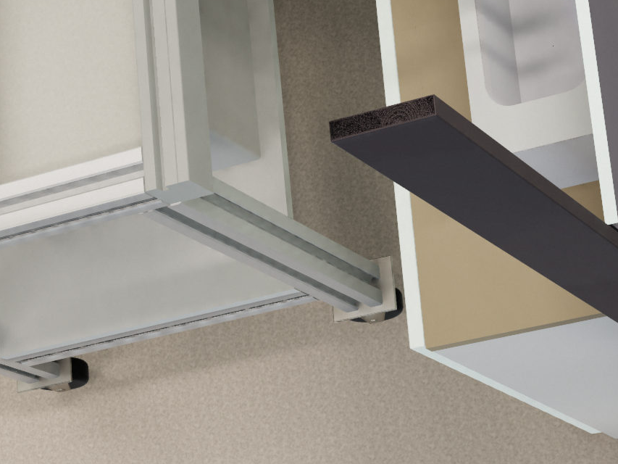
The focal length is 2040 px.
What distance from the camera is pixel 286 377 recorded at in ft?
6.749

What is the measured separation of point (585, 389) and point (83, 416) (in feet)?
2.189

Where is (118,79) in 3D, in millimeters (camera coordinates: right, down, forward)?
(-155, -124, 1662)

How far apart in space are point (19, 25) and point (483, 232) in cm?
64.3

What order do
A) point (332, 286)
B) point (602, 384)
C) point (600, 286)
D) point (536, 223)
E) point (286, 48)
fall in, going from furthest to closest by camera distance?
point (286, 48)
point (332, 286)
point (602, 384)
point (600, 286)
point (536, 223)

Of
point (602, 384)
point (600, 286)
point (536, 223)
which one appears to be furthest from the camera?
point (602, 384)

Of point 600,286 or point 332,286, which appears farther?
point 332,286

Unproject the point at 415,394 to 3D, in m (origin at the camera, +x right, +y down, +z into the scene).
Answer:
(0.104, 0.158, 1.988)

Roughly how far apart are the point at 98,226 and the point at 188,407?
240 millimetres

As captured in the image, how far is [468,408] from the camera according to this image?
77.14 inches

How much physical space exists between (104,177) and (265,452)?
525 mm

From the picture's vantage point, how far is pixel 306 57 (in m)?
2.138

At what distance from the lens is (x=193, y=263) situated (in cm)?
191.2

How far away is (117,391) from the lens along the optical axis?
2144 mm

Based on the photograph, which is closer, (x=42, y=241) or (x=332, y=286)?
(x=332, y=286)

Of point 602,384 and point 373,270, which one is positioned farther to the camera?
point 373,270

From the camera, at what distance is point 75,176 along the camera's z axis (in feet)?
5.276

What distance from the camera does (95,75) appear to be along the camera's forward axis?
1.673 m

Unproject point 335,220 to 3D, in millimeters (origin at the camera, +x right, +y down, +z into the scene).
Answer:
(27, -11, 2075)

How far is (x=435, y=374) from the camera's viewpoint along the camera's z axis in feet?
6.507

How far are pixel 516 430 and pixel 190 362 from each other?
370 mm

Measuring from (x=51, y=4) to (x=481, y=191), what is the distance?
2.214 ft

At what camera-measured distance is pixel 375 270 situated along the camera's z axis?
1933mm
